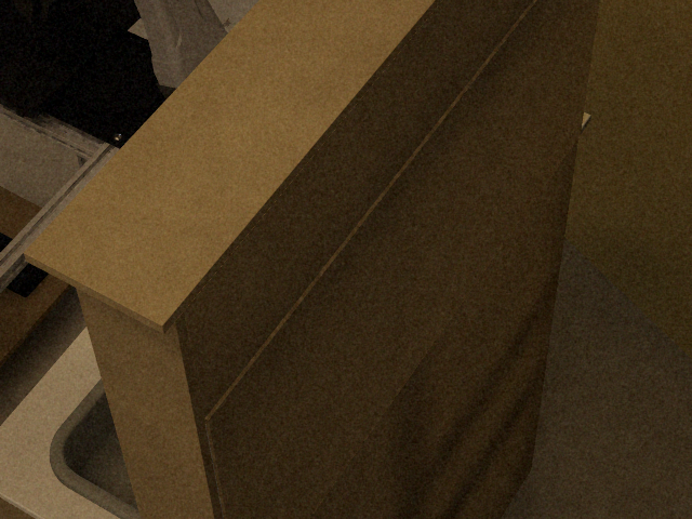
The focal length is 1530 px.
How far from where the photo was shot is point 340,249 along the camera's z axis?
3.591 ft

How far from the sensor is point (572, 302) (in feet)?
7.42

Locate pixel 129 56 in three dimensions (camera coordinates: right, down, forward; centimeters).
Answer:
(-23.1, -21.6, 163.1)

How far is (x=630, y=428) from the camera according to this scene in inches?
83.78

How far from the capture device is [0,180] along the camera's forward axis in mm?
2432

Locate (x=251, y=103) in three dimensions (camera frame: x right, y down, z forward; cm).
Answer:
(-6.2, -10.2, 100.3)

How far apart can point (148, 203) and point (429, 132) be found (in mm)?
285

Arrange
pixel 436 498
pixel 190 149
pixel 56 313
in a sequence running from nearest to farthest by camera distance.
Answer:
1. pixel 190 149
2. pixel 436 498
3. pixel 56 313

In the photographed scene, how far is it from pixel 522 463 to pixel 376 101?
1071mm

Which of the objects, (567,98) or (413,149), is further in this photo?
(567,98)

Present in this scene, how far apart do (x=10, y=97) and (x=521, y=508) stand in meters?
0.90

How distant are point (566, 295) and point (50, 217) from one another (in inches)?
38.44

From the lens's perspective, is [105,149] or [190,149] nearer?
[190,149]

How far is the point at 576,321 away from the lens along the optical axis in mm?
2239

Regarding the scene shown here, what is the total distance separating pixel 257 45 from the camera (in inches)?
40.72

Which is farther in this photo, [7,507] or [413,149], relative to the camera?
[7,507]

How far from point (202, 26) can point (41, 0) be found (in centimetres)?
29.6

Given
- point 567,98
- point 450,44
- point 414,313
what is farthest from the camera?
point 567,98

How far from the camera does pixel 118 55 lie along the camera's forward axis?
5.356 ft

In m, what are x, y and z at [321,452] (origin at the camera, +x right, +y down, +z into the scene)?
(-0.020, 0.158, 1.252)

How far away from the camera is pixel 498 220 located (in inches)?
55.97

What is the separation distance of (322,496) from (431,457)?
0.969 ft

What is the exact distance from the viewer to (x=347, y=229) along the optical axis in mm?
1096
